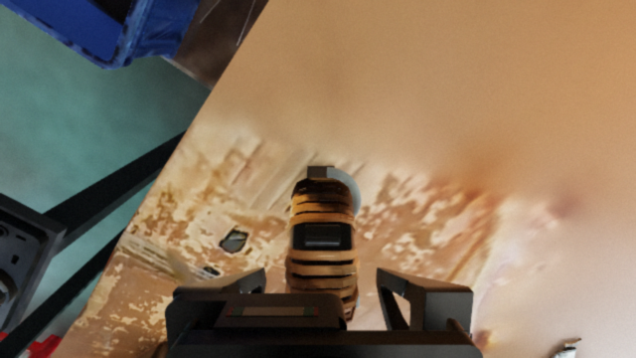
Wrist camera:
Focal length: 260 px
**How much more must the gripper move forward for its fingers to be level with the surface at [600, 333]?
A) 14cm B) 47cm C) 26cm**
A

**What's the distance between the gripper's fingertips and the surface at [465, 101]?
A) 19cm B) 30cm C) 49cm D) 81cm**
A

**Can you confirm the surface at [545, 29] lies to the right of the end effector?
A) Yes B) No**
A

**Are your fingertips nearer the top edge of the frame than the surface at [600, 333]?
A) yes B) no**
A

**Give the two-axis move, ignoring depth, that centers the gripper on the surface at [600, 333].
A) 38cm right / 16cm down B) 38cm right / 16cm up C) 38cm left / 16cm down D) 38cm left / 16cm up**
A

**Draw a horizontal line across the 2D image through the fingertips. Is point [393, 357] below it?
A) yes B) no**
A

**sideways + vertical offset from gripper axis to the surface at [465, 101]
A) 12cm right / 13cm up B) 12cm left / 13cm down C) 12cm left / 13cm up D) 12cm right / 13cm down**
A

